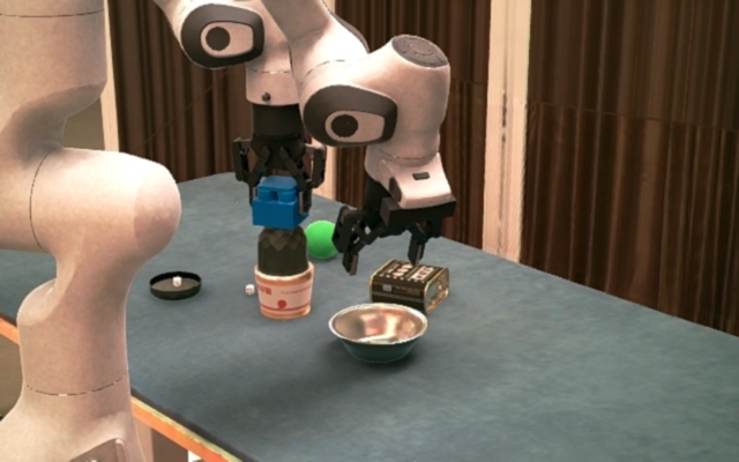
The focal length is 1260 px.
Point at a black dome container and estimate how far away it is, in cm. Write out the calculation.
Pixel: (283, 248)
Opposite edges: (257, 251), (308, 250)
Size in pixels = sqrt((308 - 257)**2 + (251 - 250)**2) = 51 px
Real size ~ 7.4 cm
Depth = focal length * real size / size in pixels = 1260 * 7.4 / 51 = 182.8 cm
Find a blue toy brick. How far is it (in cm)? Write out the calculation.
Pixel: (284, 199)
Opposite edges: (278, 227), (283, 176)
Size in pixels = sqrt((283 - 278)**2 + (227 - 176)**2) = 51 px
Real size ~ 7.7 cm
Depth = focal length * real size / size in pixels = 1260 * 7.7 / 51 = 190.2 cm
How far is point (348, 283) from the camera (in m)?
1.983
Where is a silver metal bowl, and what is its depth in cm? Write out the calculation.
Pixel: (357, 325)
Opposite edges: (333, 333), (423, 333)
Size in pixels = 423 - 333 = 90 px
Real size ~ 12.1 cm
Depth = focal length * real size / size in pixels = 1260 * 12.1 / 90 = 169.4 cm
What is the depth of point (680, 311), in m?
2.434
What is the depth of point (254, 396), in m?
1.623
